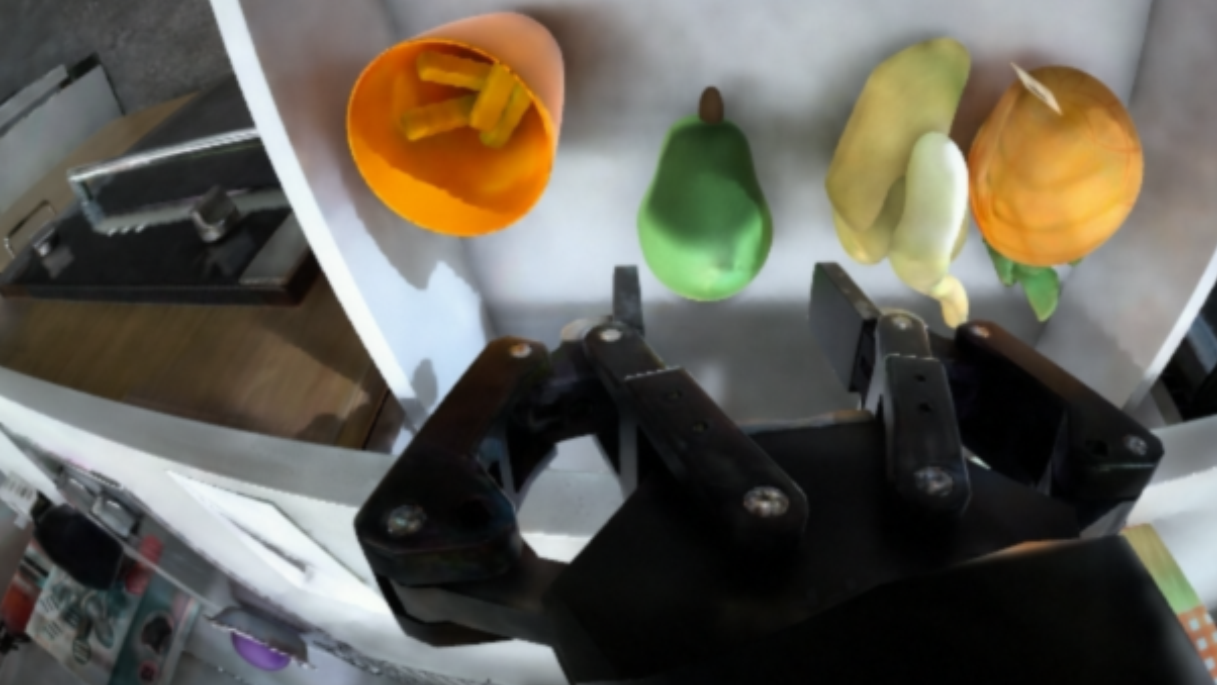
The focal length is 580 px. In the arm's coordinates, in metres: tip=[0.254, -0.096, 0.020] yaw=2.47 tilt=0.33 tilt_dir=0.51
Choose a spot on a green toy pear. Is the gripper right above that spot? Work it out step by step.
Green toy pear: at (720, 233)
Going straight down, the gripper lands at: (720, 184)
Offset right in the image ~ 0.001 m
Offset up in the image ~ -0.016 m
Image right, in the arm's axes = (cos(yaw), sin(yaw)) = (cos(2.47), sin(2.47)) = (-0.783, 0.622)
Image up, in the arm's axes = (-sin(yaw), cos(yaw)) = (-0.622, -0.783)
Move = offset right * image right + offset up * image up = 0.001 * (-0.783, 0.622) + (-0.016) * (-0.622, -0.783) = (0.009, 0.013) m
Goal = tip + move = (0.254, -0.096) + (0.009, 0.013) = (0.263, -0.083) m
Length of the move = sqrt(0.009**2 + 0.013**2) = 0.016 m
Lined up (within 0.02 m)? 0.016 < 0.02, so yes
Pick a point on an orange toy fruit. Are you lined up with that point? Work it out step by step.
Orange toy fruit: at (1080, 162)
Going straight down, the gripper lands at: (720, 184)
Offset right in the image ~ 0.135 m
Offset up in the image ~ 0.036 m
Image right, in the arm's axes = (cos(yaw), sin(yaw)) = (cos(2.47), sin(2.47)) = (-0.783, 0.622)
Image up, in the arm's axes = (-sin(yaw), cos(yaw)) = (-0.622, -0.783)
Move = offset right * image right + offset up * image up = 0.135 * (-0.783, 0.622) + 0.036 * (-0.622, -0.783) = (-0.128, 0.056) m
Goal = tip + move = (0.254, -0.096) + (-0.128, 0.056) = (0.126, -0.040) m
Length of the move = sqrt((-0.128)**2 + 0.056**2) = 0.140 m
Lined up (within 0.02 m)? 0.140 >= 0.02, so no
